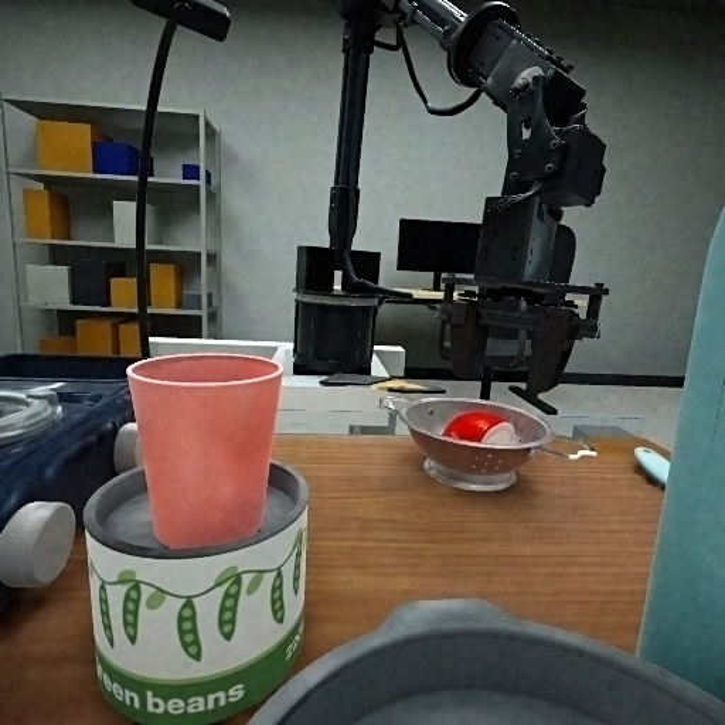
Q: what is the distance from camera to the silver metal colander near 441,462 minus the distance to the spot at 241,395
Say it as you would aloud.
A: One hundred fifty-eight millimetres
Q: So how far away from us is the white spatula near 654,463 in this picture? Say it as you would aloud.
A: Three hundred eleven millimetres
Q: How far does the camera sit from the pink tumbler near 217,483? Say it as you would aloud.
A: One hundred twenty-six millimetres
